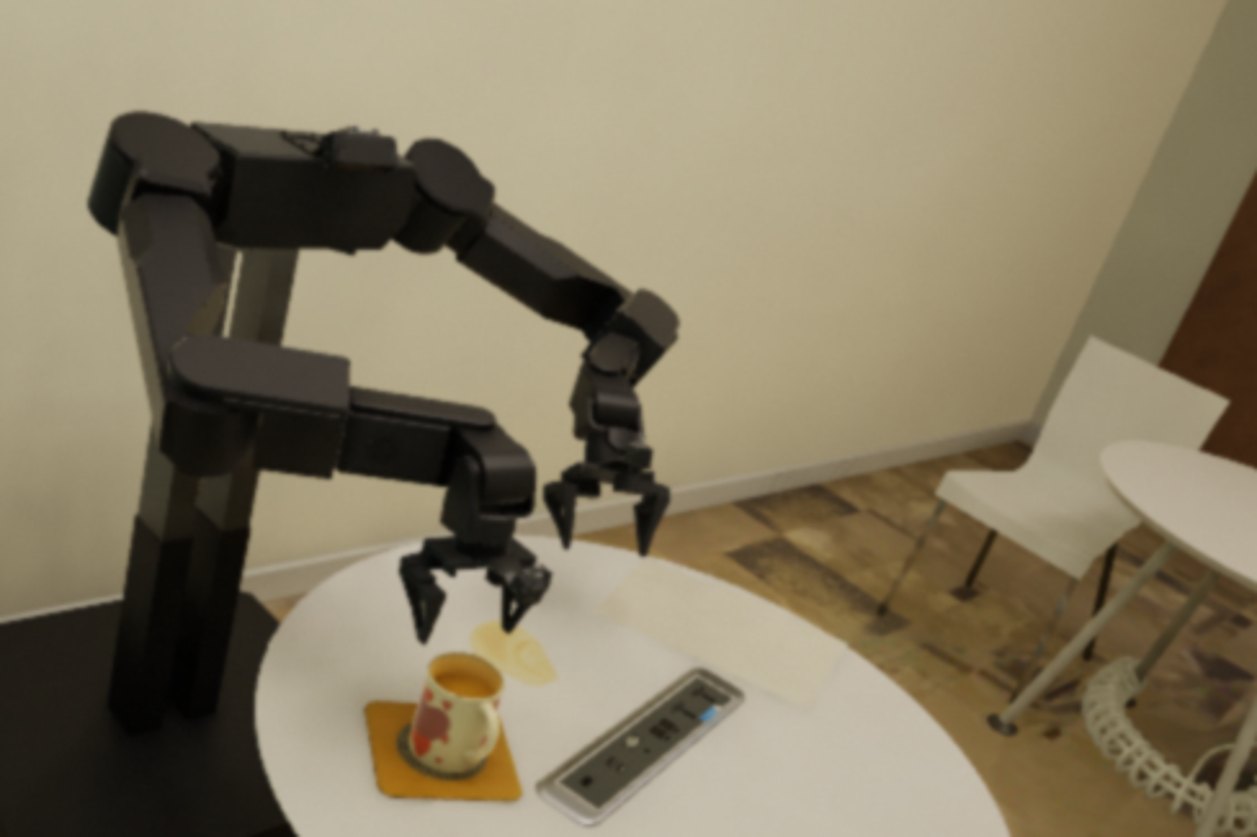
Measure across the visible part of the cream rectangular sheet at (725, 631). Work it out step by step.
Actual span ≈ 30.1 cm
Endpoints: (620, 584), (820, 674)
Span in pixels = √((820 − 620)² + (674 − 584)²) = 219 px
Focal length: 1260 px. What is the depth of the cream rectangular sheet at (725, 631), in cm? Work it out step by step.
Distance from the camera = focal length × actual span / span in pixels = 1260 × 30.1 / 219 = 173.2 cm
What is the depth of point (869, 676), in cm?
174.5
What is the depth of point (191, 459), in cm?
119.1
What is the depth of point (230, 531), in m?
1.863
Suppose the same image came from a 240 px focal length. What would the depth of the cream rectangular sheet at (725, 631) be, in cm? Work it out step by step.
Distance from the camera = focal length × actual span / span in pixels = 240 × 30.1 / 219 = 33.0 cm
